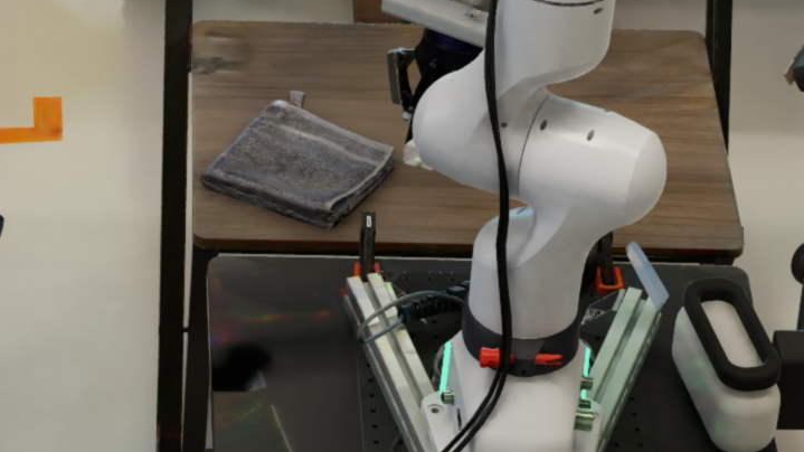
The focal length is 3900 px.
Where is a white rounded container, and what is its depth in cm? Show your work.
Position in the image: (747, 361)
Edge pixels: (689, 283), (767, 445)
Apparent size = sqrt((767 - 689)^2 + (445 - 283)^2) = 180 px
Real size ≈ 19.3 cm
Depth = focal length * real size / apparent size = 3900 * 19.3 / 180 = 418.2 cm
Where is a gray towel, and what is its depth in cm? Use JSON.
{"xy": [283, 150], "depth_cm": 451.2}
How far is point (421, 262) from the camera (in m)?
4.314
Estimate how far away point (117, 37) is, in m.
5.997
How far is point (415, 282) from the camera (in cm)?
426.5
